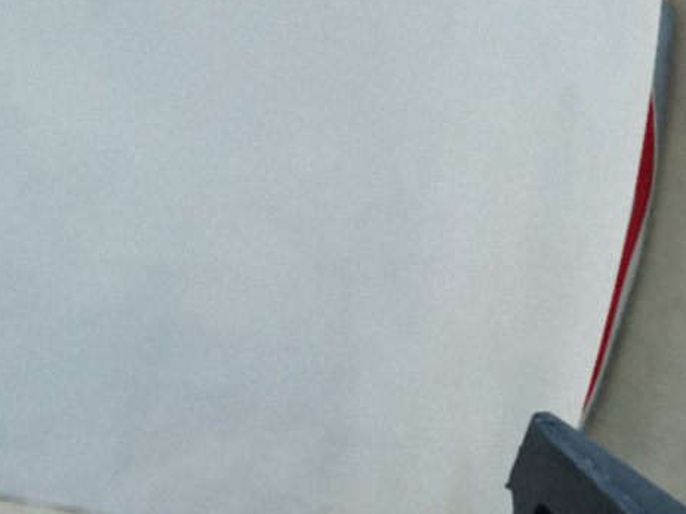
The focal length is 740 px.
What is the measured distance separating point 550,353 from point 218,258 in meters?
0.11

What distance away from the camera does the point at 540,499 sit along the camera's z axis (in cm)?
10.1

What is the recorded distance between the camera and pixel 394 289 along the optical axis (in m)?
0.11

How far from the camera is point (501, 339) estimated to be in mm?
146

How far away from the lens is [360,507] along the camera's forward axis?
0.11m

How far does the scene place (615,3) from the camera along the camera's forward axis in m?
0.19

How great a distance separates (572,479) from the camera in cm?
9.2

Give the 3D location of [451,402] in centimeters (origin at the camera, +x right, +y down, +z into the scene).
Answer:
(2.0, 2.6, 13.2)

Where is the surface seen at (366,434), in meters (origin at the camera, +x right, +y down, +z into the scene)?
(0.004, 0.026, 0.110)

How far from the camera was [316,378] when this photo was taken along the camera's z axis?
0.319 feet

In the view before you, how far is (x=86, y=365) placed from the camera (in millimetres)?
67

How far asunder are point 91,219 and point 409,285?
0.193 feet

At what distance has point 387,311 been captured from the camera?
11.0 centimetres

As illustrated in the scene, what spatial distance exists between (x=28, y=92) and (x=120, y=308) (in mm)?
23

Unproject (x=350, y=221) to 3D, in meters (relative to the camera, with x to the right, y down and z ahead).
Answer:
(0.001, -0.005, 0.099)
